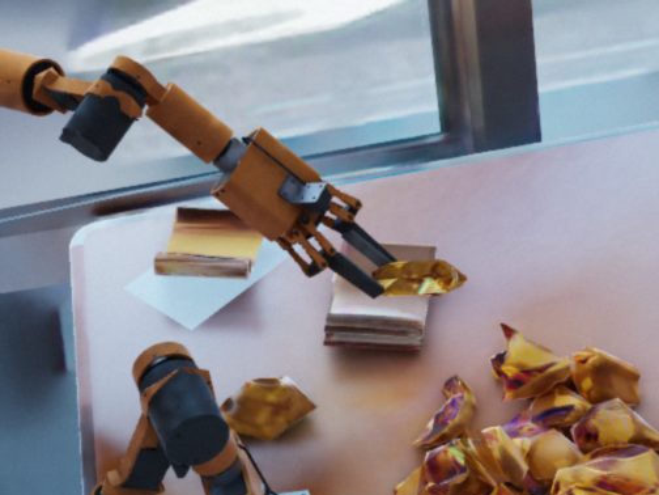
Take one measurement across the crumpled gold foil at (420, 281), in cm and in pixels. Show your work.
True span ≈ 3.6 cm
Edges: (420, 260), (420, 294)
Apparent span = 294 - 260 = 34 px
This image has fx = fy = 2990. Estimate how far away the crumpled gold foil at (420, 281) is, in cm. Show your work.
Depth = focal length · true span / apparent span = 2990 · 3.6 / 34 = 316.6 cm
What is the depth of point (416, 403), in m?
3.120
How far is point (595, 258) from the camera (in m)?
3.254
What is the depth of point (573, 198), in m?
3.328
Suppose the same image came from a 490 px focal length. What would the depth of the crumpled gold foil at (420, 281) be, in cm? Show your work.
Depth = focal length · true span / apparent span = 490 · 3.6 / 34 = 51.9 cm
